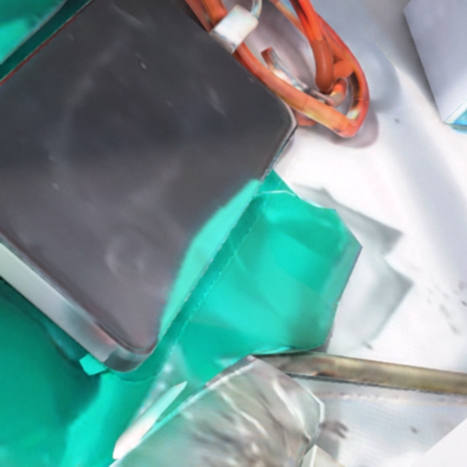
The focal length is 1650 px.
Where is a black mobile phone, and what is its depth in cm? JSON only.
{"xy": [176, 122], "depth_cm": 48.6}
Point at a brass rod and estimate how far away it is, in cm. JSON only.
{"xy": [448, 382], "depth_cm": 51.0}
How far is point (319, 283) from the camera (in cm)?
50.9
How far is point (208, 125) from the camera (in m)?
0.497
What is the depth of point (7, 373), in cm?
39.1
